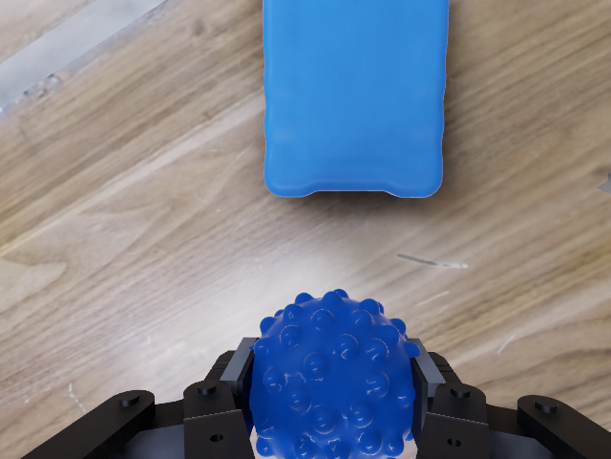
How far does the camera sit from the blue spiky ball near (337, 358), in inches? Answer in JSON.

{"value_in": 4.6}

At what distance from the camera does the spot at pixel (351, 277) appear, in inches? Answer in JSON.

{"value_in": 9.1}

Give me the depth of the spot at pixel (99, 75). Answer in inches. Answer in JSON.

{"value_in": 9.0}

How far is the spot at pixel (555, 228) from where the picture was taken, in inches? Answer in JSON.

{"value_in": 8.7}

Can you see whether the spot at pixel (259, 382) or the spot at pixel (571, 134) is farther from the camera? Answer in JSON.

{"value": "spot at pixel (571, 134)"}

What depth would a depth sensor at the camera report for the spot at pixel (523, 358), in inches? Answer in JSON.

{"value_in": 9.0}

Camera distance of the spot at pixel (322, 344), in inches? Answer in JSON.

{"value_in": 4.7}

